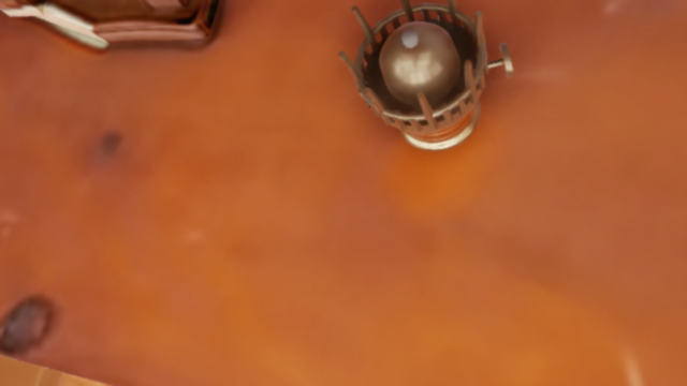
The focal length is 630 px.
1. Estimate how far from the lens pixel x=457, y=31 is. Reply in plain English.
It's roughly 15.7 cm from the lens.
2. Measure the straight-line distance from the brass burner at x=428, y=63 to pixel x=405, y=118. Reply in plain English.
Around 1.3 cm.
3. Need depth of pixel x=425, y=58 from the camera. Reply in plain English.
Its depth is about 14.3 cm.
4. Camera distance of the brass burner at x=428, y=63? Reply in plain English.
Maybe 14.3 cm.
